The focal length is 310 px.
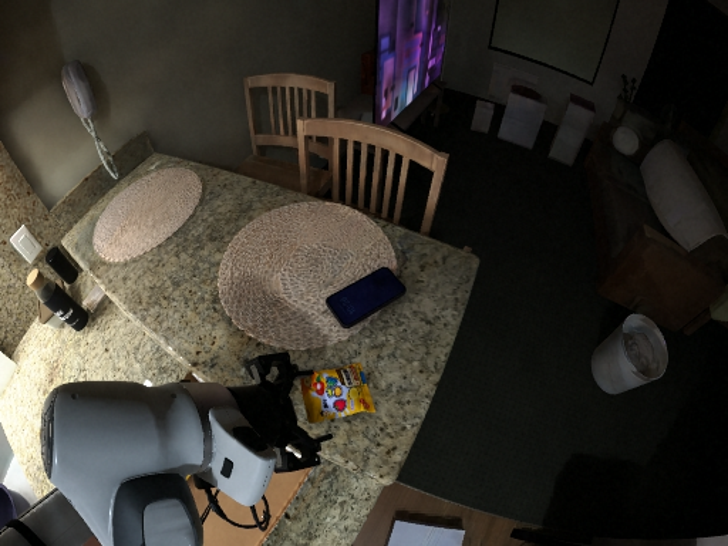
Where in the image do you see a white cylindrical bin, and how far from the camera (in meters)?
(619, 370), 1.200 meters

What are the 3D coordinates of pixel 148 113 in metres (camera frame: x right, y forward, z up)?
(-0.789, 0.858, 0.586)

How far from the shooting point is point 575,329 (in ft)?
5.249

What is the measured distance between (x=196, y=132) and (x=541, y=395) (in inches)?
81.48

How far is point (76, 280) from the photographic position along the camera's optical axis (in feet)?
2.442

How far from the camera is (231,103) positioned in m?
1.211

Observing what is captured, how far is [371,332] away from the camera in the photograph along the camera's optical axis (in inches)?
21.90

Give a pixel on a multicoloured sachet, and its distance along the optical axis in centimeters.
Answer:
[323,390], 47.2 centimeters

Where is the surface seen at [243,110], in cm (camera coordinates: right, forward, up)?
(-58.1, 130.6, 78.7)

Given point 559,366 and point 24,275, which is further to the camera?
point 559,366

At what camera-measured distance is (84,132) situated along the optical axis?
2.153ft

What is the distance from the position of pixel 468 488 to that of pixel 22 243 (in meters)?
1.942

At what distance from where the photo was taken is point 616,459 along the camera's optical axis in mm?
1110

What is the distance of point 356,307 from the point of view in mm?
565

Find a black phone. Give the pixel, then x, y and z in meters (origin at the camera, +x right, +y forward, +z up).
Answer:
(373, 287), at (0.017, 0.591, -0.028)

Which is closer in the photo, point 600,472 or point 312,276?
point 312,276

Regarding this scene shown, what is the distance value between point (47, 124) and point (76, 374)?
0.739 metres

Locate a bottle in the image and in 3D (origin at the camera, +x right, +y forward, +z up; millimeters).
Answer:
[66,306], at (-803, 575, -90)

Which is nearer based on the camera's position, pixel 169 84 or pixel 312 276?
pixel 312 276

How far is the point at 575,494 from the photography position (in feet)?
3.432

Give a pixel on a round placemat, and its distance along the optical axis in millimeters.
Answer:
(339, 239), 678 millimeters

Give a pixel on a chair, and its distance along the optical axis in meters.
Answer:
(276, 172), 1.327 meters

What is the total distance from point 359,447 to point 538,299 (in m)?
1.685
